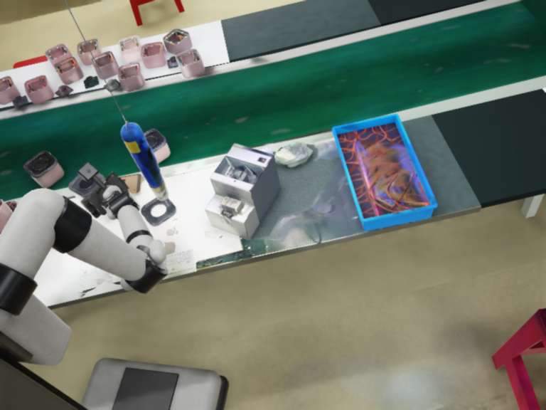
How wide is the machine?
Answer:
around 0.6ft
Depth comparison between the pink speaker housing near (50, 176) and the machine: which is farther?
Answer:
the pink speaker housing
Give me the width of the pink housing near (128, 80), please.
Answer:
around 0.3ft
